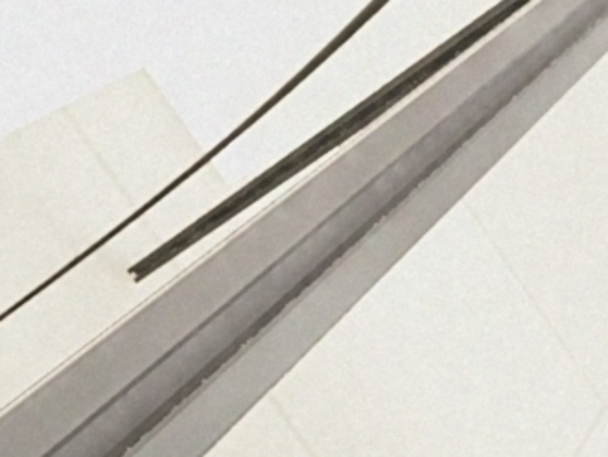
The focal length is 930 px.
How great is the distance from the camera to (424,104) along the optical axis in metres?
0.171

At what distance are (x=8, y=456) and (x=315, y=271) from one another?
6.0cm

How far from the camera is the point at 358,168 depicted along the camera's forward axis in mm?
154

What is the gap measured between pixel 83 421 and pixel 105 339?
1.1cm

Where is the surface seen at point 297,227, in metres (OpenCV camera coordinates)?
(-0.001, 0.000, 0.141)

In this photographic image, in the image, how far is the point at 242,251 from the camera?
0.133 m

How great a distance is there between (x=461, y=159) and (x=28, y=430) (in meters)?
0.097

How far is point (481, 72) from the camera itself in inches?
7.33

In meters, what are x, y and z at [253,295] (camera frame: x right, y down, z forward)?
(-0.008, 0.010, 0.139)

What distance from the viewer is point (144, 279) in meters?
0.997

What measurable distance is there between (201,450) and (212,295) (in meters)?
0.021

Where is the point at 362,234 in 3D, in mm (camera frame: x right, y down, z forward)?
(10, 1, 156)

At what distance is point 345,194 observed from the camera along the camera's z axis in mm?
150

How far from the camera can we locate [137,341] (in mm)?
117

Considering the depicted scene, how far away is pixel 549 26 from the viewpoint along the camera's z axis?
0.209 meters

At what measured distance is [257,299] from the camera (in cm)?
13.9
